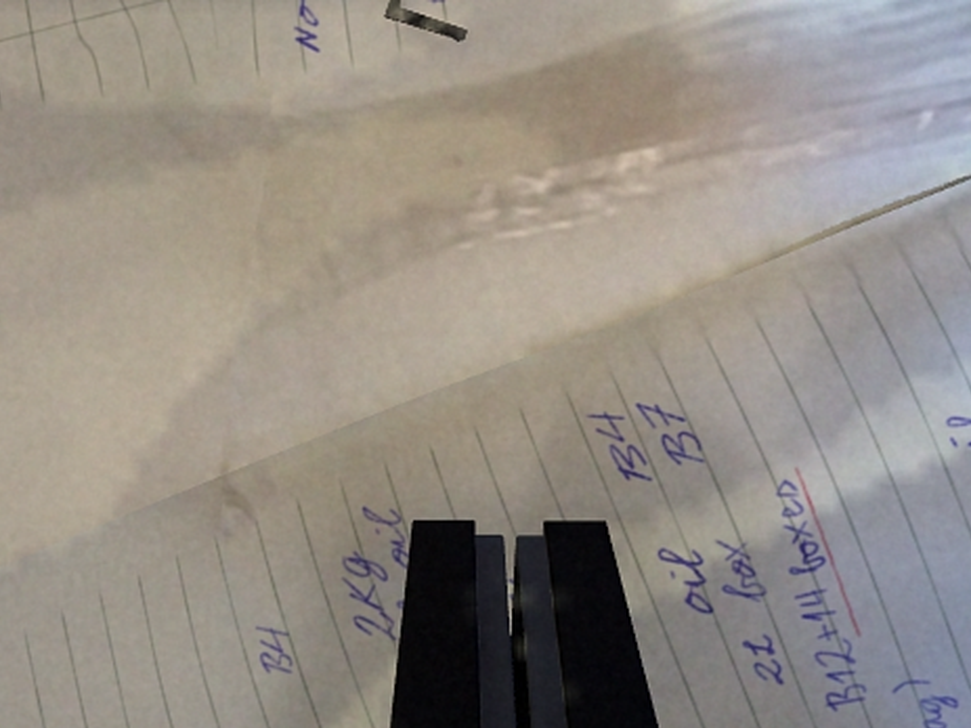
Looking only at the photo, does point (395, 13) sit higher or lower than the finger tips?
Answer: higher
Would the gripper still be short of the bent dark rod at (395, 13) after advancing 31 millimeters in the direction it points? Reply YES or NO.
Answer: YES
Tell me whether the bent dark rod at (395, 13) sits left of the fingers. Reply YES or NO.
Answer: YES
